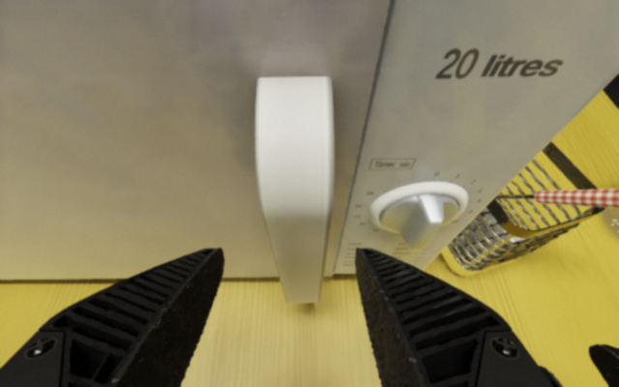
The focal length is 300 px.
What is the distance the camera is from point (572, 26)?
79 millimetres

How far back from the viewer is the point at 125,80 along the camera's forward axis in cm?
9.0

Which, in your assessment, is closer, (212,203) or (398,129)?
(398,129)

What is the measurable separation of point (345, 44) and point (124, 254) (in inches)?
8.18

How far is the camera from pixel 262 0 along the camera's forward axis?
0.071 metres

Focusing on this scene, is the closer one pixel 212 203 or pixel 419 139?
pixel 419 139

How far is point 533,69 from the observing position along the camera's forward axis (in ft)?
0.294

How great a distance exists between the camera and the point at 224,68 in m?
0.087

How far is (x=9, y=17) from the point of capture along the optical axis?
0.074 metres

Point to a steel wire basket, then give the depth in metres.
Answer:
(484, 241), 0.274 metres

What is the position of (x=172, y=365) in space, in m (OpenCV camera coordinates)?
(-0.036, 0.045, 0.078)

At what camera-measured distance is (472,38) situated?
8.1 cm

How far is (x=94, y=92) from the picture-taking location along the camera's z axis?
9.3cm

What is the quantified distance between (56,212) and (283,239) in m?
0.133

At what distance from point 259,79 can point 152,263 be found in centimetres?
19.3

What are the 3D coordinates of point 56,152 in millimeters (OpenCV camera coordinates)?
(-99, -16, 117)

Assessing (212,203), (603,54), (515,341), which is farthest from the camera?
(212,203)

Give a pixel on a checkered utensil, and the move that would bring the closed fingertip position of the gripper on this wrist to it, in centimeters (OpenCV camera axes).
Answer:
(576, 195), offset (18.8, -2.2, 8.1)
